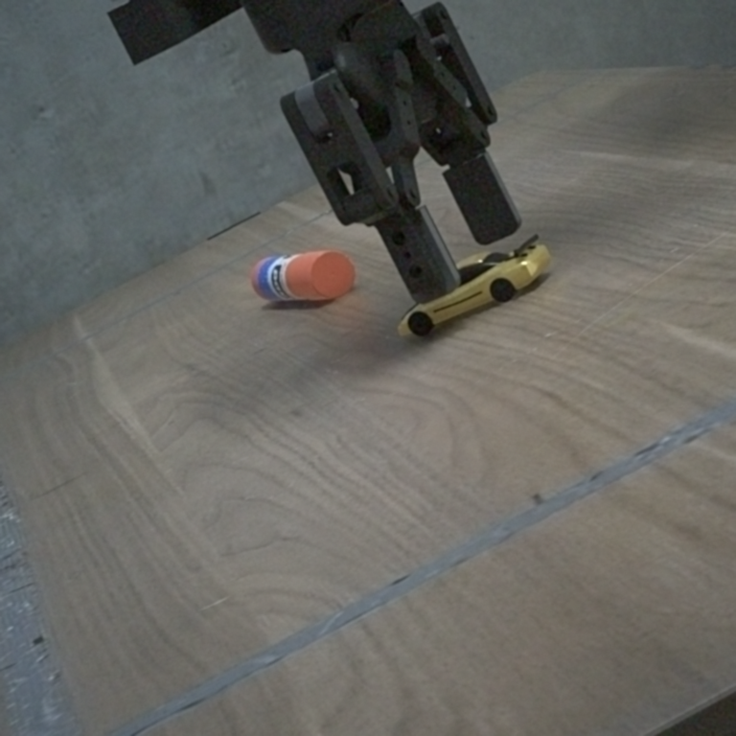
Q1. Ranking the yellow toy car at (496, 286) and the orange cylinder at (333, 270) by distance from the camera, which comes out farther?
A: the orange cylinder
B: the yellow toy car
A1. A

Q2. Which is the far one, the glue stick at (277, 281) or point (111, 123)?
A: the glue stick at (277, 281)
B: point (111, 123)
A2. B

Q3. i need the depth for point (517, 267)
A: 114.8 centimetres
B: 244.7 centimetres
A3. A

